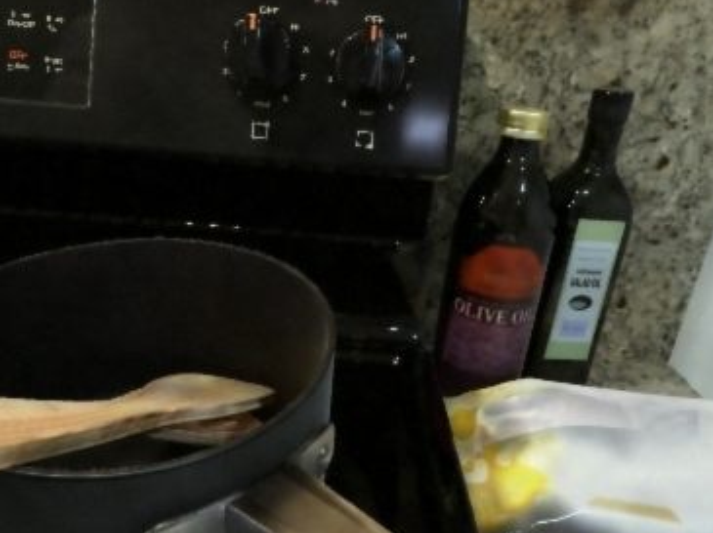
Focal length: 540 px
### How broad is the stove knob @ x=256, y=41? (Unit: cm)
4.8 cm

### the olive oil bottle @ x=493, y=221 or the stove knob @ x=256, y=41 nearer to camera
the stove knob

